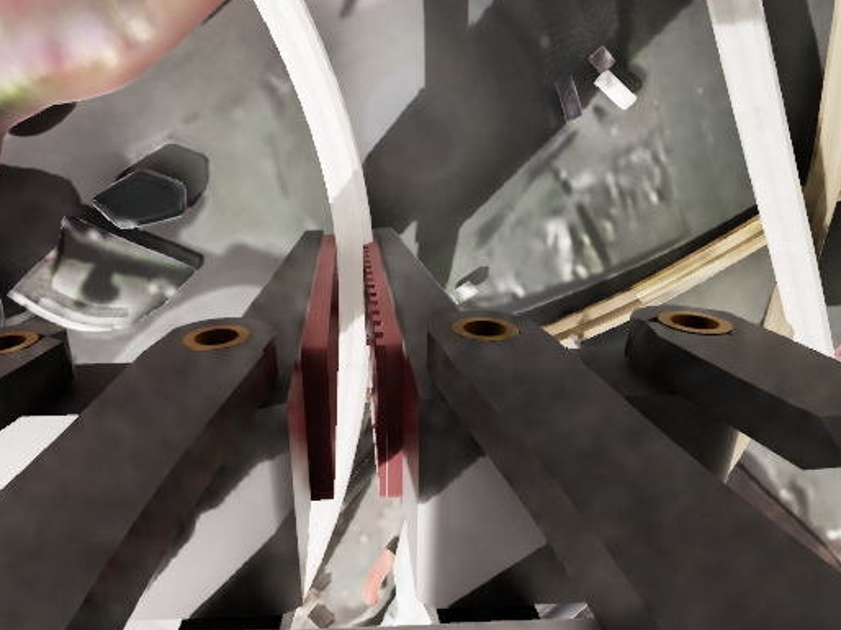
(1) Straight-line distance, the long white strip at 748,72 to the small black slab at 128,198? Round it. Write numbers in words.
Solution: Fifteen centimetres
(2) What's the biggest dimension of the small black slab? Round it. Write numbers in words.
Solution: Two centimetres
